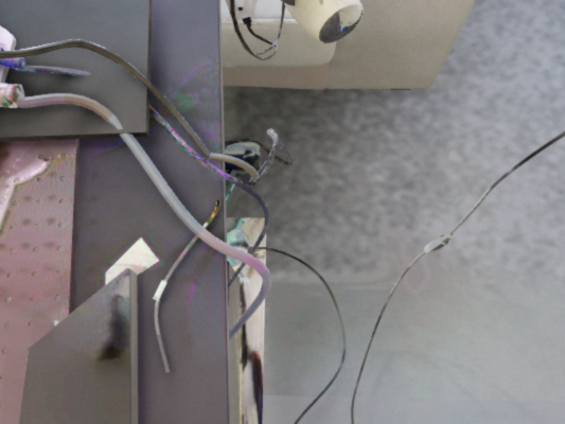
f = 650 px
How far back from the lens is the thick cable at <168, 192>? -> That's 66.9 centimeters.
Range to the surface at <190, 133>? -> 69.3 centimeters, roughly.
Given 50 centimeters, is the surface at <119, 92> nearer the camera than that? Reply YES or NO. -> NO.
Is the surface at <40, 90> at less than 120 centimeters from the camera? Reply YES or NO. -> YES.
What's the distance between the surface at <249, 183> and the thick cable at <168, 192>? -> About 9.3 centimeters.
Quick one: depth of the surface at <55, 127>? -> 67.8 centimeters, roughly.
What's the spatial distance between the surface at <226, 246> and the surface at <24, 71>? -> They're about 28.6 centimeters apart.
